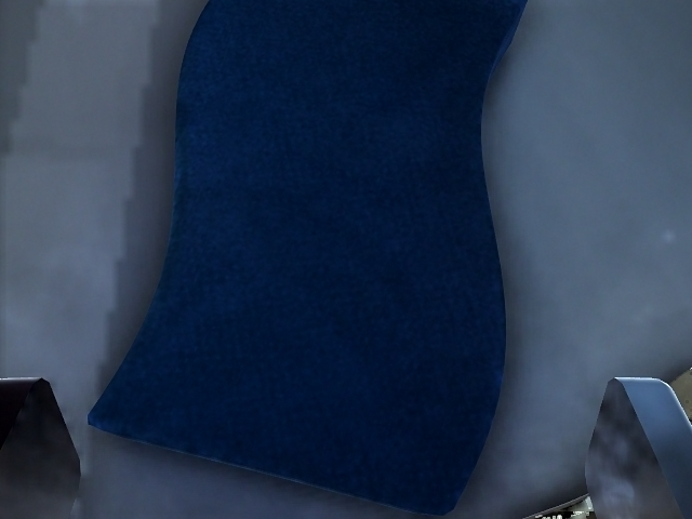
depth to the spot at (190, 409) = 11.1 centimetres
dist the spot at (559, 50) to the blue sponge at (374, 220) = 7.2 centimetres
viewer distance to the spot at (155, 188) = 14.4 centimetres
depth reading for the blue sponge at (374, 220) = 12.3 centimetres
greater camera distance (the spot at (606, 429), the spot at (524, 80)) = the spot at (524, 80)
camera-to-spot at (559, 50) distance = 15.8 centimetres
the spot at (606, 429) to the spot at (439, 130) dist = 6.8 centimetres
